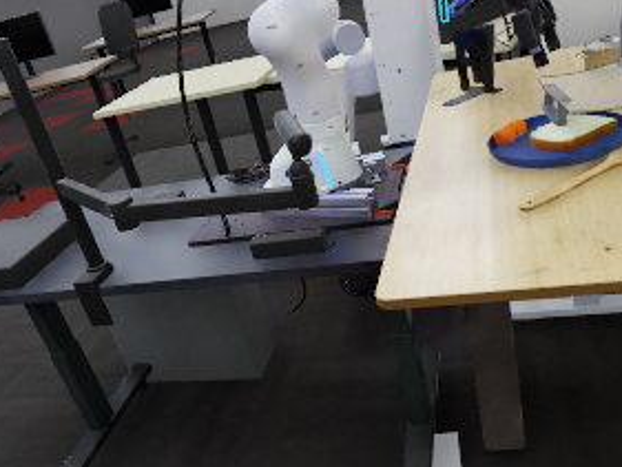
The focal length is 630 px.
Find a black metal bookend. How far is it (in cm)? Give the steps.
Pixel: (461, 38)
Opposite edges: (472, 28), (472, 97)
Span in the image = 97 - 28 = 69 px
Actual span ≈ 16.5 cm
Distance = focal length × actual span / span in the image = 630 × 16.5 / 69 = 150.7 cm
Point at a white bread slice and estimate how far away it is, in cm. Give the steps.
Pixel: (552, 133)
Opposite edges: (536, 148), (604, 117)
Span in the image = √((604 - 536)² + (148 - 117)²) = 75 px
Actual span ≈ 13.9 cm
Distance = focal length × actual span / span in the image = 630 × 13.9 / 75 = 116.8 cm
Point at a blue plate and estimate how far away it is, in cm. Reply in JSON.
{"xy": [525, 156], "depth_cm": 112.5}
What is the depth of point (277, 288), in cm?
267.5
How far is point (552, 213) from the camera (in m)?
0.92
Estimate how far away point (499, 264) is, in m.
0.83
